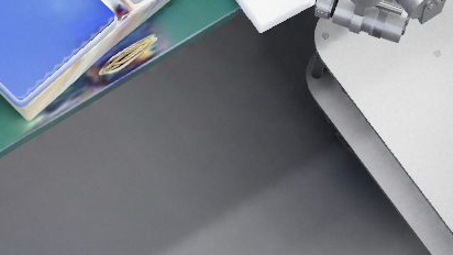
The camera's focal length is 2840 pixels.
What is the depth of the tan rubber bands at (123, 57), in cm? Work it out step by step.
Physical size ≈ 11.2 cm
Opposite edges: (99, 74), (155, 37)
Size in the image = √((155 − 99)² + (74 − 37)²) = 67 px
Distance = focal length × physical size ÷ size in the image = 2840 × 11.2 ÷ 67 = 474.7 cm
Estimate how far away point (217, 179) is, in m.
5.29
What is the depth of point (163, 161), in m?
5.30
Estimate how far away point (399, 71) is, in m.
4.92
